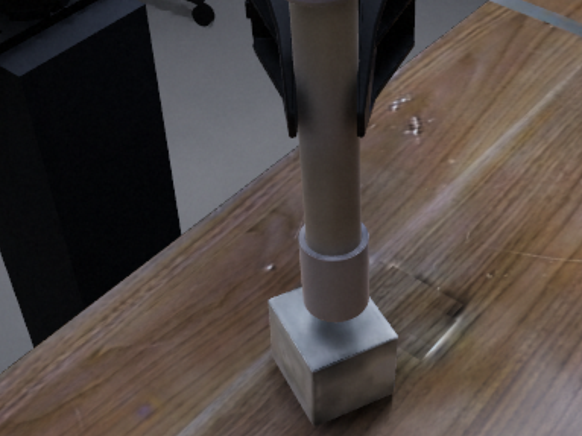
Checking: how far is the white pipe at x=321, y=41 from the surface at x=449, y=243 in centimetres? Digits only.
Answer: 27.1
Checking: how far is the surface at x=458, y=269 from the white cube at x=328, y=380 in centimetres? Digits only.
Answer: 14.4
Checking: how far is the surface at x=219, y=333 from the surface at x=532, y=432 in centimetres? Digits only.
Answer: 18.6
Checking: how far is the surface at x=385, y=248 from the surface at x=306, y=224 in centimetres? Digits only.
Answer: 17.4
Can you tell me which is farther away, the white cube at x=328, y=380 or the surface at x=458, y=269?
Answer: surface at x=458, y=269
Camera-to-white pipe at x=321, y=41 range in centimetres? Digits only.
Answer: 36.1
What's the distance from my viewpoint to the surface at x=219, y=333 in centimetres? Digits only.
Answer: 55.4
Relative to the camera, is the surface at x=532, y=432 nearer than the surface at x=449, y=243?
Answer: yes
